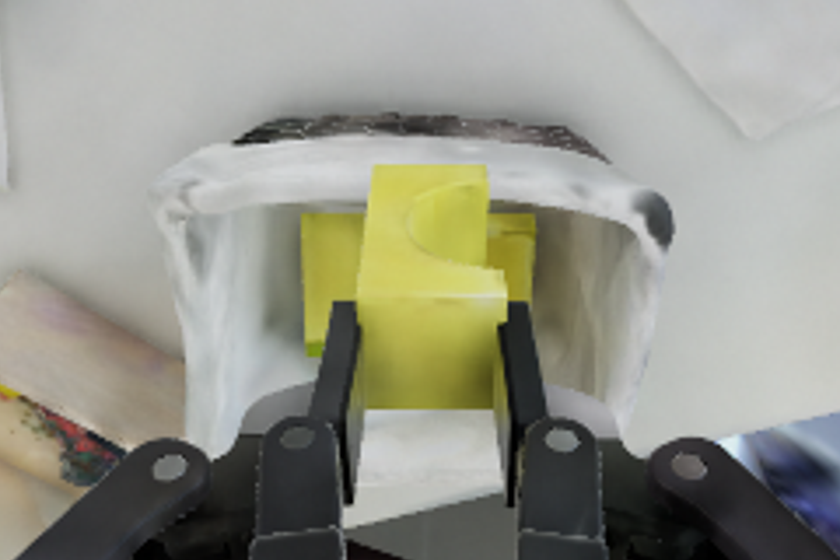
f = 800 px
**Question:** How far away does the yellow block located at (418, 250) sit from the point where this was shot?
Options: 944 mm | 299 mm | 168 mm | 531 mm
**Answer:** 168 mm

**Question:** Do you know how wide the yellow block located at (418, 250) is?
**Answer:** 29 mm

